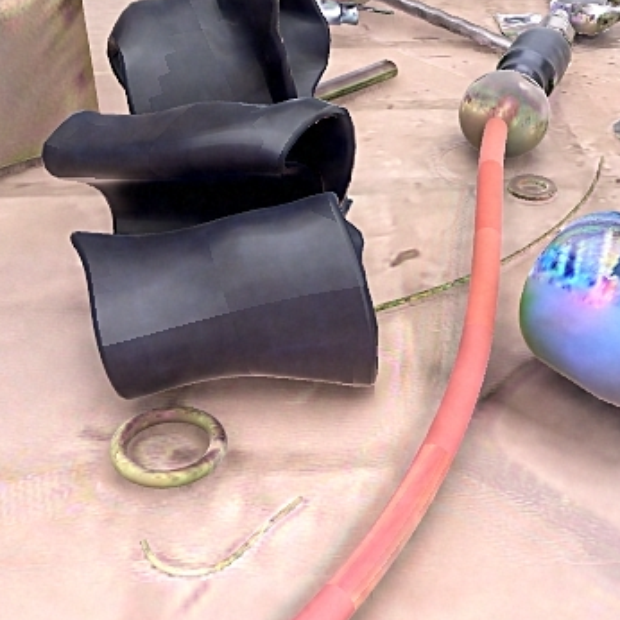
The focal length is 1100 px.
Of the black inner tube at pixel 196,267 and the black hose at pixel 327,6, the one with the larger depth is the black hose.
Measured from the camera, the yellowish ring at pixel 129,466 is 37 cm away.
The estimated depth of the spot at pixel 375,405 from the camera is 40 cm.
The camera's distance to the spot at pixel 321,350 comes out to 38 cm.
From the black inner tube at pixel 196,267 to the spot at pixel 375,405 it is 8 cm.
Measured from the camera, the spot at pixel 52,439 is 39 cm away.
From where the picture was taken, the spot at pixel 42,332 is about 45 cm away.
